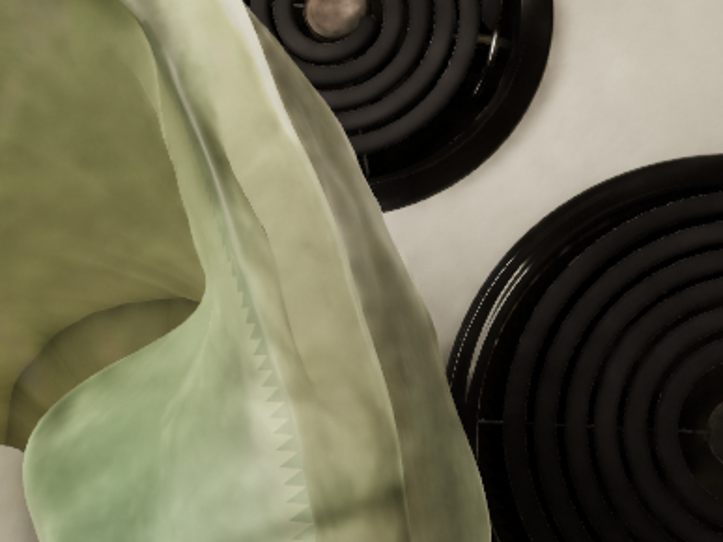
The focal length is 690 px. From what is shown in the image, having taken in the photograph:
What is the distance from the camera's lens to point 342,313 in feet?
0.352

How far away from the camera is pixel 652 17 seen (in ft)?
1.070

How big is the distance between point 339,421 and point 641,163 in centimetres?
25.5

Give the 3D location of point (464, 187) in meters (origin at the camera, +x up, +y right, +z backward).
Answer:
(0.036, 0.046, -0.315)

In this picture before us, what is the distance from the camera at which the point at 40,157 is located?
17.8 centimetres

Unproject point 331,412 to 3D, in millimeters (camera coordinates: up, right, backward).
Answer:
(-21, -5, -103)

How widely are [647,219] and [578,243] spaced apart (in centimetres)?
3.1

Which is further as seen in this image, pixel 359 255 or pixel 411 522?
pixel 359 255

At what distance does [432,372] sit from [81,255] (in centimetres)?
14.7

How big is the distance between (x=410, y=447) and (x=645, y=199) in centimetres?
22.9

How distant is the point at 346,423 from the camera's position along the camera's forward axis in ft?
0.336

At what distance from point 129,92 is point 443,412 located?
0.095 metres

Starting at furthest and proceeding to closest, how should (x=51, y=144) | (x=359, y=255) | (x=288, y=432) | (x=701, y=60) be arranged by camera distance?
1. (x=701, y=60)
2. (x=51, y=144)
3. (x=359, y=255)
4. (x=288, y=432)

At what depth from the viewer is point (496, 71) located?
1.096 feet

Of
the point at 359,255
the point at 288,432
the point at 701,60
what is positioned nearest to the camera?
the point at 288,432

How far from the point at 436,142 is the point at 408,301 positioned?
0.203 m

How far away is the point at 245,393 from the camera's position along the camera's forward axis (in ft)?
0.348

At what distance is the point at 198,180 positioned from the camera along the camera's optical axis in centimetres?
11.3

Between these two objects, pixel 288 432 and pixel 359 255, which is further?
pixel 359 255

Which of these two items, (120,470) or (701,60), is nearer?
(120,470)

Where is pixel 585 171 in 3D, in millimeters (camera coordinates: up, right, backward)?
(43, 98, -314)

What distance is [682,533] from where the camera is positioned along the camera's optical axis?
0.887 ft

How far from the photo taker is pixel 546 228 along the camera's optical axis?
305mm
